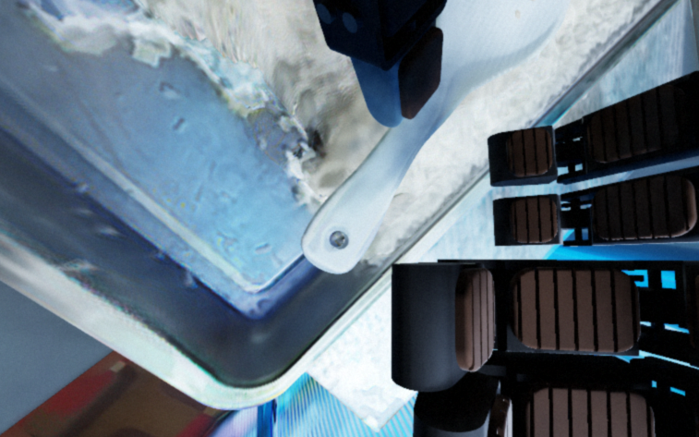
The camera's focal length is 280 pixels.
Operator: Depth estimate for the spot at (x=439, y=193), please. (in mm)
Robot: I'd estimate 179 millimeters.
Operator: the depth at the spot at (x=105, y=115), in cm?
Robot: Estimated at 17.9 centimeters.
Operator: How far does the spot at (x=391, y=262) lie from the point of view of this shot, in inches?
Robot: The depth is 6.9 inches.
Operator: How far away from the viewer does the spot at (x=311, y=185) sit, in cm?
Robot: It's about 19.9 centimeters away.
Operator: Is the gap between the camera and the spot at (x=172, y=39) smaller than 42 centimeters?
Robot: yes
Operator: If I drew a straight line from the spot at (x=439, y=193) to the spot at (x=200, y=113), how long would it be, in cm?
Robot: Looks like 15.3 centimeters.
